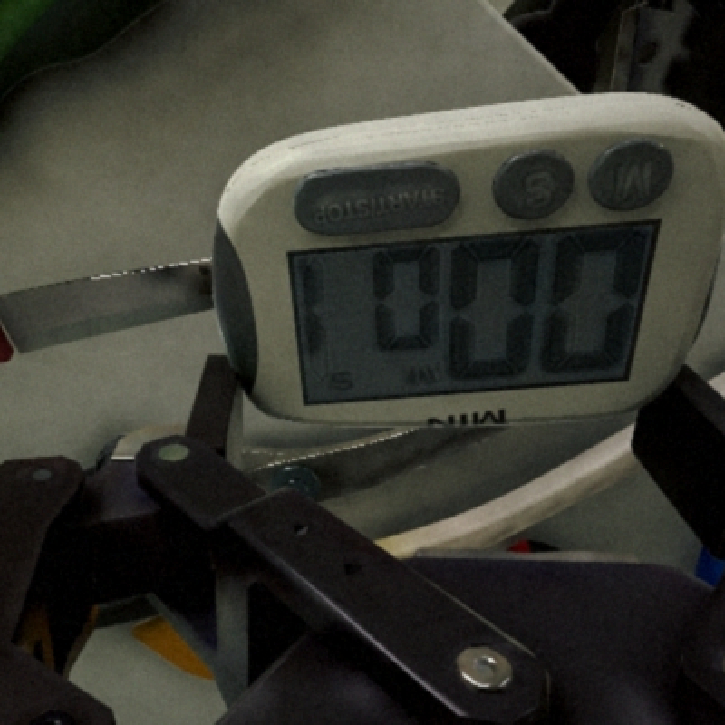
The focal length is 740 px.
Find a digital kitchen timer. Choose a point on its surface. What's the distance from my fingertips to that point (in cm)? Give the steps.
Where the fingertips would meet: at (430, 375), depth ≈ 16.9 cm
Digital kitchen timer: at (472, 274), depth ≈ 12.9 cm
Ahead = object depth - fingertip depth = 12.9 - 16.9 = -4.0 cm
Right of the fingertips ≈ 0.0 cm
Down from the fingertips ≈ -1.8 cm
Straight-line distance = sqrt(ahead^2 + right^2 + down^2) = sqrt((-4.0)^2 + 0.0^2 + (-1.8)^2) = 4.4 cm
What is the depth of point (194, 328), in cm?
23.5
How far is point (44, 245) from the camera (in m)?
0.22
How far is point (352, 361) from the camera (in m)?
0.14
